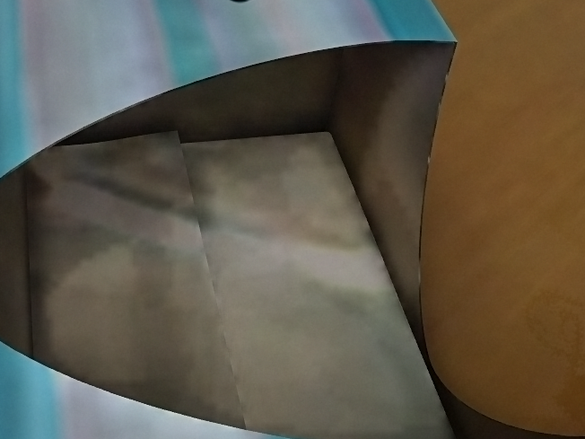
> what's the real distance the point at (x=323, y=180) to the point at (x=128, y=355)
Close to 97 millimeters.
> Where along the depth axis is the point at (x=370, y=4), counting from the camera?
It's roughly 172 millimeters from the lens.
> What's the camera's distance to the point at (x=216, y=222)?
About 226 millimeters.
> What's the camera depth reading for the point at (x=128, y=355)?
It's about 190 millimeters away.
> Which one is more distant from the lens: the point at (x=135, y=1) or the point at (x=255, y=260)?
Farther: the point at (x=255, y=260)
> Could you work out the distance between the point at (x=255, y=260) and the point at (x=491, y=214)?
It comes to 109 millimeters.
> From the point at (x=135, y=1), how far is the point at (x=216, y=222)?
About 87 millimeters, straight-line.
